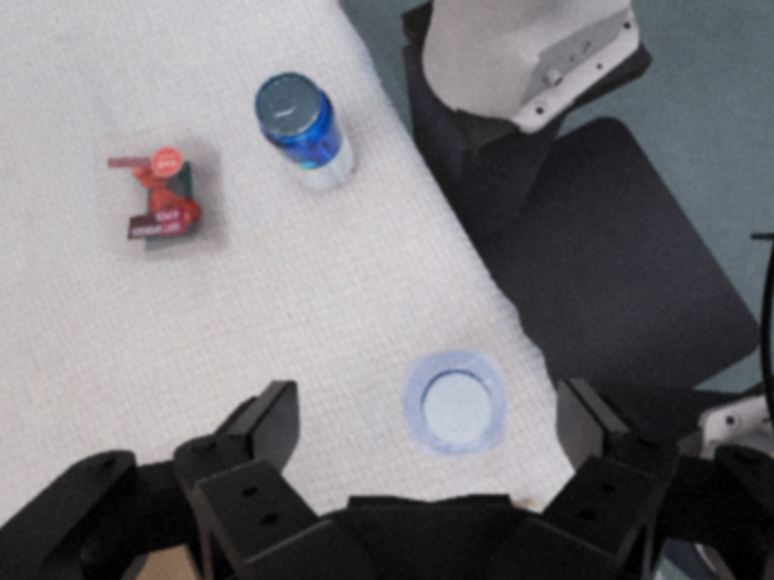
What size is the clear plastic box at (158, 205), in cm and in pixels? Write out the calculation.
Real size ≈ 12.6 cm
Edges: (152, 125), (163, 258)
Size in the image = √((163 - 152)² + (258 - 125)²) = 133 px
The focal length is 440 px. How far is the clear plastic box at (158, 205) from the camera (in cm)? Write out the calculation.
Depth = focal length · real size / size in the image = 440 · 12.6 / 133 = 41.7 cm
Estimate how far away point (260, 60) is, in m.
0.484
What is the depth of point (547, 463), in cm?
41.3
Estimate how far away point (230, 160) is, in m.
0.464
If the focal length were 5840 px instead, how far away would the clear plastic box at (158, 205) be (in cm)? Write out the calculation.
Depth = focal length · real size / size in the image = 5840 · 12.6 / 133 = 553.3 cm
